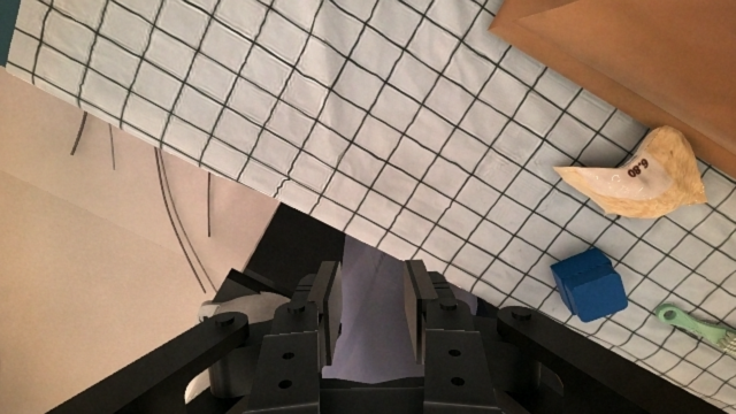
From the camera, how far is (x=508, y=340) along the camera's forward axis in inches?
3.98

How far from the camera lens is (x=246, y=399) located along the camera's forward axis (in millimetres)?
107

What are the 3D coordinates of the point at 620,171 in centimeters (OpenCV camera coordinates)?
(27.3, -3.8, 42.9)

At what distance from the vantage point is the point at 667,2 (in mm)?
198

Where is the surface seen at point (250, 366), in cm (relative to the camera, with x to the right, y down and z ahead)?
(-3.1, 4.2, 10.5)

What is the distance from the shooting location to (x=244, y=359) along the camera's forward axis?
0.104m

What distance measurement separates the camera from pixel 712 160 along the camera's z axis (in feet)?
1.477

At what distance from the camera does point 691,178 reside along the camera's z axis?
1.423 feet

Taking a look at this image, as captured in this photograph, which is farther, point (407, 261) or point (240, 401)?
point (407, 261)

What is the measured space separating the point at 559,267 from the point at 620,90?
0.225 m

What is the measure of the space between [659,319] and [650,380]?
591 mm

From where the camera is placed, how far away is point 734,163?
0.426 m

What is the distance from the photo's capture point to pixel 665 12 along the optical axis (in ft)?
0.674

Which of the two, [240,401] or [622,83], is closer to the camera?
[240,401]

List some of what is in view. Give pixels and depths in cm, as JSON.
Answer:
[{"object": "packaged snack", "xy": [626, 189], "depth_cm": 43.2}, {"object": "blue toy block", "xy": [592, 284], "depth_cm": 46.8}, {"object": "green brush", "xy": [712, 330], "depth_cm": 54.6}]

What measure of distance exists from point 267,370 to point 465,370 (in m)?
0.038

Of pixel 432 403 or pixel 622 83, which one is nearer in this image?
pixel 432 403
